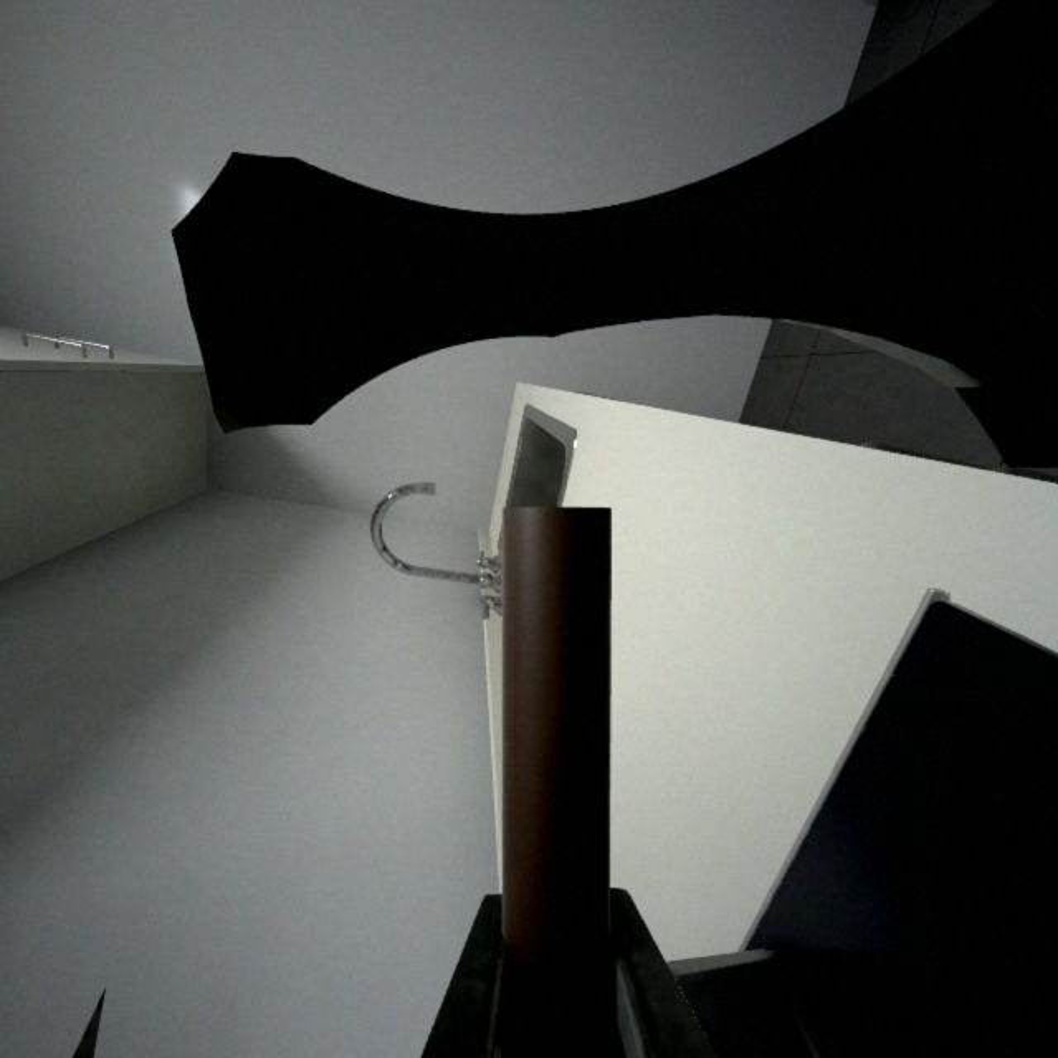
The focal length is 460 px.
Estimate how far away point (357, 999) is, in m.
0.392
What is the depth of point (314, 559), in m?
1.160
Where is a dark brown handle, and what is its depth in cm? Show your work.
Pixel: (562, 615)
Opposite edges: (502, 782), (610, 782)
Apparent span = 610 - 502 = 108 px
True span ~ 1.7 cm
Distance = focal length * true span / apparent span = 460 * 1.7 / 108 = 7.2 cm
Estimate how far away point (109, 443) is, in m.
1.036
